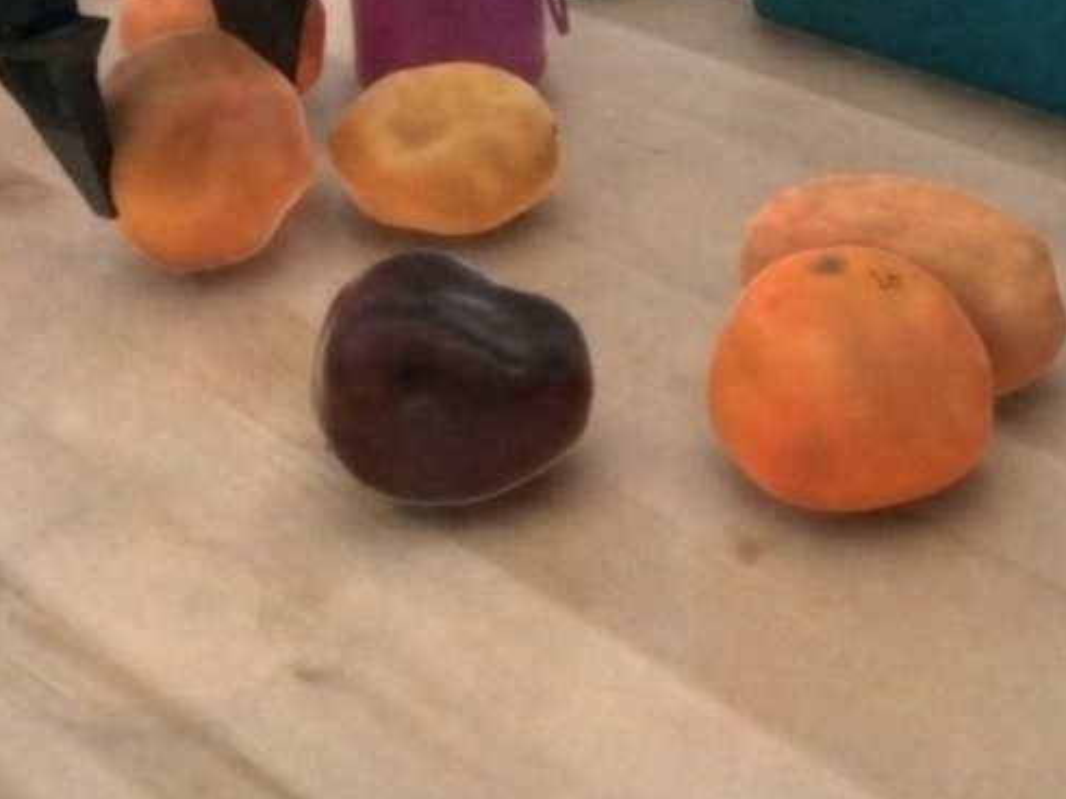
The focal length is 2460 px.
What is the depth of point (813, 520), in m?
0.648
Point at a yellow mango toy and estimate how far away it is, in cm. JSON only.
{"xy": [502, 133], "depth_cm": 78.8}
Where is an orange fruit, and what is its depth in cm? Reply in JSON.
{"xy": [231, 179], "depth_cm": 76.2}
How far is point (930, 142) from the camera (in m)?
0.850
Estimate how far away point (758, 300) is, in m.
0.644
